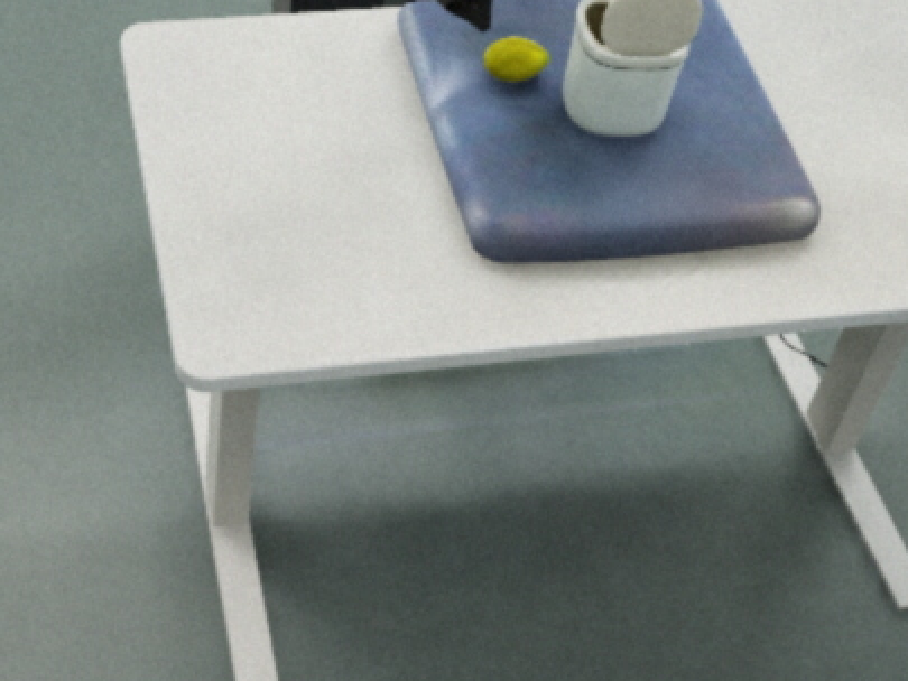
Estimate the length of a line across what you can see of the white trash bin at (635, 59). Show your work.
True size: about 13.1 cm
Edges: (571, 47), (681, 68)
Size in the image = sqrt((681 - 571)^2 + (68 - 47)^2) = 112 px
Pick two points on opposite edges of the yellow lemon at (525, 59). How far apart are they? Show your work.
True size: about 8.1 cm
Edges: (484, 59), (549, 59)
Size in the image = 549 - 484 = 65 px
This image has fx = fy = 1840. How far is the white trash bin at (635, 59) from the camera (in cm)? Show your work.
Distance = focal length * true size / size in the image = 1840 * 13.1 / 112 = 215.2 cm
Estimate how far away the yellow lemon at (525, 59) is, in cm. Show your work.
Distance = focal length * true size / size in the image = 1840 * 8.1 / 65 = 229.3 cm
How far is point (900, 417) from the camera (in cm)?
296.0
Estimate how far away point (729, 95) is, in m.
2.31
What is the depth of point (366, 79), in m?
2.36
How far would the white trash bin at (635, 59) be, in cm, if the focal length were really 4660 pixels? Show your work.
Distance = focal length * true size / size in the image = 4660 * 13.1 / 112 = 545.1 cm
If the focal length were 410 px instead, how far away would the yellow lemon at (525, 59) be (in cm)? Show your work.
Distance = focal length * true size / size in the image = 410 * 8.1 / 65 = 51.1 cm
